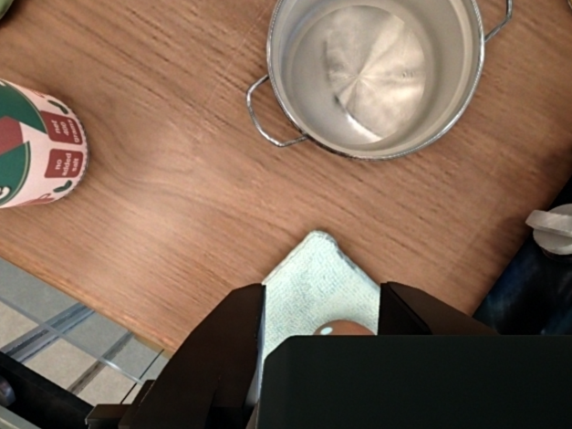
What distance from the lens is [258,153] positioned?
0.16 m

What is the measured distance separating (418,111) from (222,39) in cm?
12.0

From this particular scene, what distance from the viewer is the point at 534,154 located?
15.6cm

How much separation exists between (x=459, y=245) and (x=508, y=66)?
107 millimetres

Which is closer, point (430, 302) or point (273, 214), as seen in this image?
point (430, 302)

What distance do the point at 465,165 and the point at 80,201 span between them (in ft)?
0.77

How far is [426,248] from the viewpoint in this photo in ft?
0.54

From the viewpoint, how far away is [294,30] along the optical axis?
14.5 centimetres

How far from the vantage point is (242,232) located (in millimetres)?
166

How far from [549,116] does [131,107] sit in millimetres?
245

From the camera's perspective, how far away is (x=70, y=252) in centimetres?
17.0

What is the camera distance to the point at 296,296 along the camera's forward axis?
161 millimetres

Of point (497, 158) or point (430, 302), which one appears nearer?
point (430, 302)

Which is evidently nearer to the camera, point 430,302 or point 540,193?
point 430,302

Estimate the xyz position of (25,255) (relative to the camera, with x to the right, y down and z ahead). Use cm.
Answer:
(-16.3, 2.5, 17.1)

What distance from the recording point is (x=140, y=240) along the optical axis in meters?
0.17

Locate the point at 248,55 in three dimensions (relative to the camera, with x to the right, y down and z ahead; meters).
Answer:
(-0.022, -0.092, 0.152)
